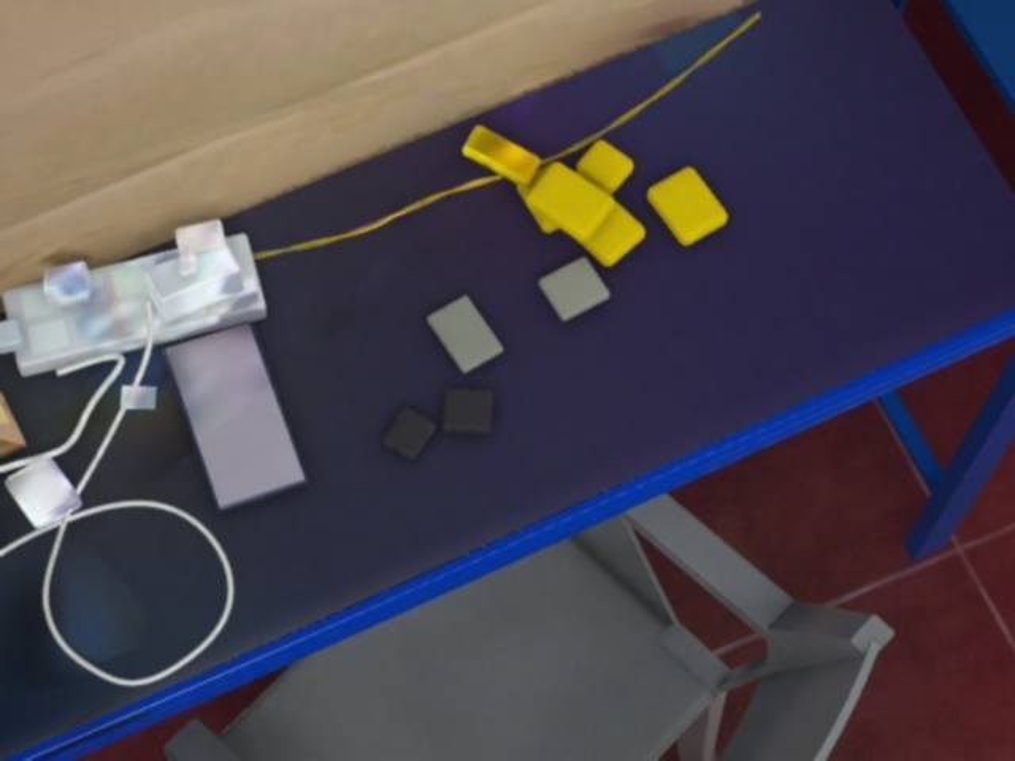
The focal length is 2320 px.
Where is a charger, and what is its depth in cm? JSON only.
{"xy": [37, 500], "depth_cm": 202.0}
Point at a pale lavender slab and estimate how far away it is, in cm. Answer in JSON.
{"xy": [251, 462], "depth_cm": 205.3}
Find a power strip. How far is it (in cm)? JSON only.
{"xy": [72, 306], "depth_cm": 208.8}
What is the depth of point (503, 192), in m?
2.182
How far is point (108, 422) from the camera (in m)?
2.073
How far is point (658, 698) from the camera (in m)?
2.353
